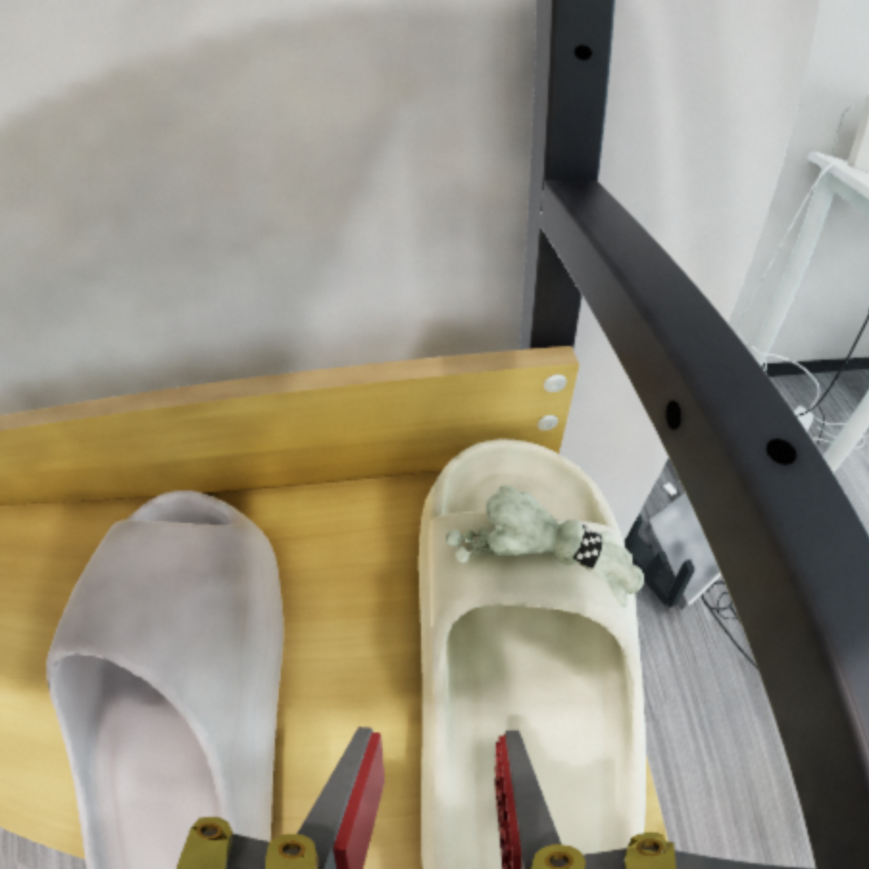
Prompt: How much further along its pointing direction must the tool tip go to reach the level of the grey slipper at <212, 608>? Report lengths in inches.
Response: 1.9 inches

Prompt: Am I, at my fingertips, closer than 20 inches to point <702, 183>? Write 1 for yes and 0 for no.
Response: 1

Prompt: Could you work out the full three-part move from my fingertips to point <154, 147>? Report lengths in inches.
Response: 5.6 inches to the left, 9.6 inches up and 1.3 inches forward

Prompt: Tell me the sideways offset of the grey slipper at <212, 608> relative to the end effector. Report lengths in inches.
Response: 3.9 inches to the left

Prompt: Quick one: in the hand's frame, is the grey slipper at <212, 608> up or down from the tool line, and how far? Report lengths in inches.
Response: 1.2 inches up

